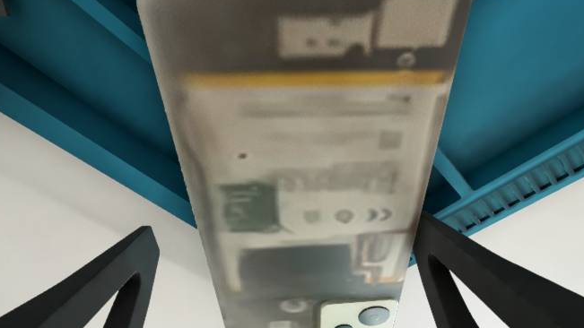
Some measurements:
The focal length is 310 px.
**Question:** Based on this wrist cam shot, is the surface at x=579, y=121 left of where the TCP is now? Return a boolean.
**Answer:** False

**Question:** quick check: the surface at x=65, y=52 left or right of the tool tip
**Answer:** Left.

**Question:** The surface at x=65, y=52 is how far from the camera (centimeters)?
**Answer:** 9.3 cm.

